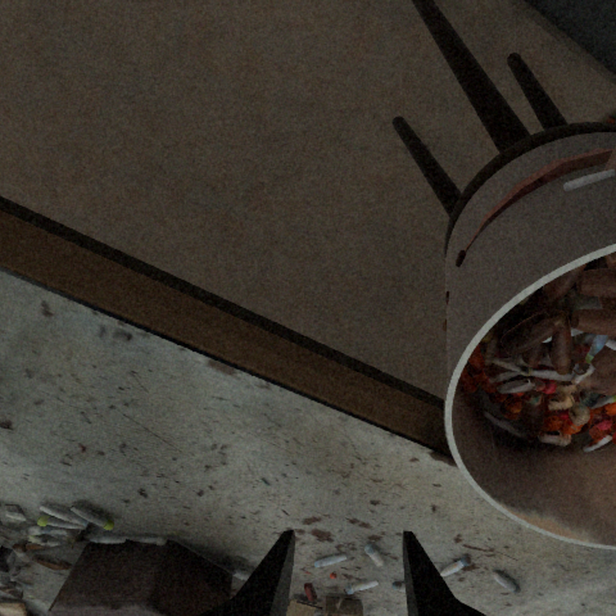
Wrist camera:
Question: Along the gripper's forward direction, how far do the fingertips have left to the spot at pixel (x=504, y=447) (millimeters)?
Answer: 159 millimeters or so.

Question: Estimate the gripper-frame move that brings the fingertips to the spot at pixel (x=1, y=560). (in millimeters)
Answer: 229 millimeters to the left, 146 millimeters down and 167 millimeters forward to get there.

Question: From the wrist camera, does the spot at pixel (x=504, y=447) show up left or right of the gripper?
Answer: Pretty sure it's right.

